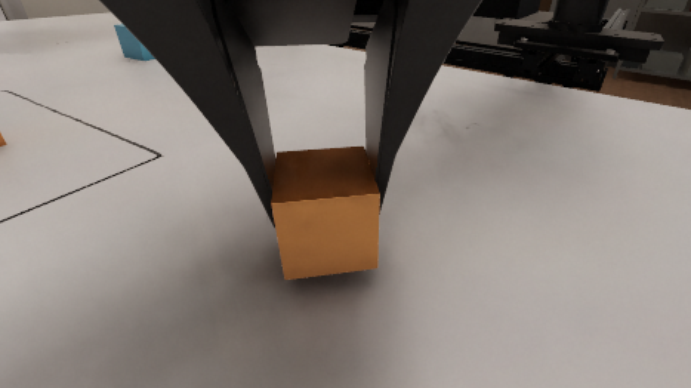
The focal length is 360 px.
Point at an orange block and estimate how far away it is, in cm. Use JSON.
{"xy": [332, 211], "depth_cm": 13.6}
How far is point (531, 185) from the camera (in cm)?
23.6
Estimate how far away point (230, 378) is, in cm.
12.2
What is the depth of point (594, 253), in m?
0.182
